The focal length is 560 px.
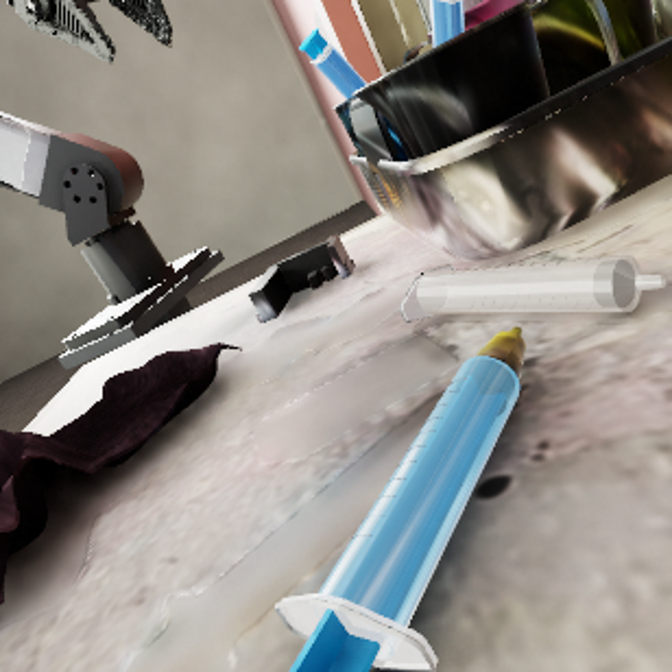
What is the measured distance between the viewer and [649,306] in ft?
0.470

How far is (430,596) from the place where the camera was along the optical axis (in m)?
0.097

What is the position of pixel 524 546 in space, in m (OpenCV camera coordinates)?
(0.033, 0.036, 0.096)

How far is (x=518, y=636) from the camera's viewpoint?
83 millimetres

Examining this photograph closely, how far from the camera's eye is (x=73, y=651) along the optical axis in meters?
0.131

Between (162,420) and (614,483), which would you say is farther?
(162,420)

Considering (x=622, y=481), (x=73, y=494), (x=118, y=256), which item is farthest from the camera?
(x=118, y=256)

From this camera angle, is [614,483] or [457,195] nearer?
[614,483]

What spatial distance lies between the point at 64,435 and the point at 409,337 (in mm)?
188

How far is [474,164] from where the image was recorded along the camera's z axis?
202 mm

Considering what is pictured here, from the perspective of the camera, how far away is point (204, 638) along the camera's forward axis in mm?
115

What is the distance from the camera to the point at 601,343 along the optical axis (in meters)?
0.139

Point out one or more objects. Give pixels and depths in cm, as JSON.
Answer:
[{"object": "blue syringe", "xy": [422, 529], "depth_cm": 9.5}, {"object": "black cup", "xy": [476, 97], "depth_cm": 20.1}]

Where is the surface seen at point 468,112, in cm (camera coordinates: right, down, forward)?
(4.8, -8.2, 20.4)

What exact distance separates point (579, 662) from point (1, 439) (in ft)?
0.637

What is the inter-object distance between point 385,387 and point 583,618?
0.099 metres

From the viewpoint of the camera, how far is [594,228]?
20.6cm

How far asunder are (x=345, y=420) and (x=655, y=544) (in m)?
0.095
